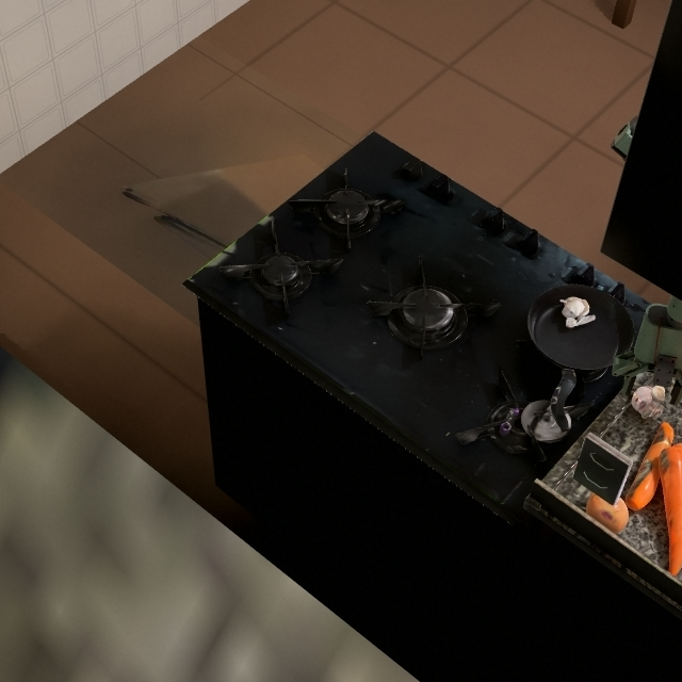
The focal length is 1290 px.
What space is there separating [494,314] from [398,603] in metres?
0.68

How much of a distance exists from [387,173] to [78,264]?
115.6 centimetres

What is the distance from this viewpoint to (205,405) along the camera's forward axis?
310.0 centimetres

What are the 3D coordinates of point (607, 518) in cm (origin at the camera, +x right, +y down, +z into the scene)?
(39.5, 26.3, 191.3)

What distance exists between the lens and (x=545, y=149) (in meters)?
3.66

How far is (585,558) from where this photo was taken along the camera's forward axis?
6.888 feet

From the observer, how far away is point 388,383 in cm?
220.2

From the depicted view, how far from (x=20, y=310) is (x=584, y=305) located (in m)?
1.60

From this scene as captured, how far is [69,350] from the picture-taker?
3187mm

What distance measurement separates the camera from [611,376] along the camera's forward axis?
2.22 metres

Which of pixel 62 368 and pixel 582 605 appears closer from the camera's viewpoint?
pixel 582 605

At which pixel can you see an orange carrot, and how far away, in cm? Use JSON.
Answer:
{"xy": [639, 496], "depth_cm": 196.3}

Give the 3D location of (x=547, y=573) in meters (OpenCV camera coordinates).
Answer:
(0.336, 0.380, 2.107)

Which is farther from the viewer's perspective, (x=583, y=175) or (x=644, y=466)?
(x=583, y=175)

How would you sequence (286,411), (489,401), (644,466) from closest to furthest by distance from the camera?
(644,466)
(489,401)
(286,411)

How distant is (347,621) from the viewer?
2.77 meters

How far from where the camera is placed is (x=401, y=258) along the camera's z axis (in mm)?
2371

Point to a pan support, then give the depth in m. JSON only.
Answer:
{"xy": [469, 438], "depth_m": 2.122}

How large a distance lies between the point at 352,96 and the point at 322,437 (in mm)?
1657
